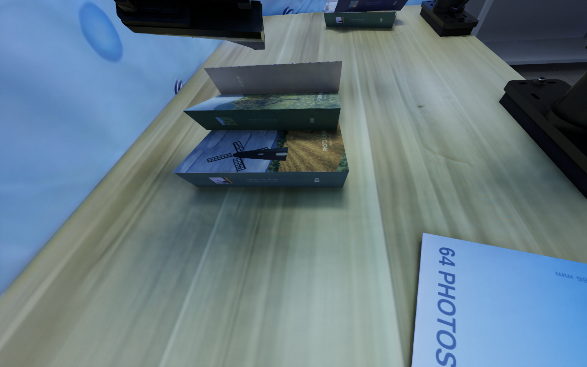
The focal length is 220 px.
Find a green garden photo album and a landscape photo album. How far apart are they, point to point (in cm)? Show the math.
Green garden photo album: pixel (284, 110), depth ≈ 23.5 cm
Landscape photo album: pixel (287, 158), depth ≈ 22.6 cm
Gap across the image ≈ 5.3 cm
Depth gap = 23.5 − 22.6 = 0.9 cm
Distance = √(gap across the image² + depth gap²) = √(5.3² + 0.9²) = 5.4 cm
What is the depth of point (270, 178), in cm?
22.7
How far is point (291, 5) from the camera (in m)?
0.727
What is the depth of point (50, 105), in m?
0.224
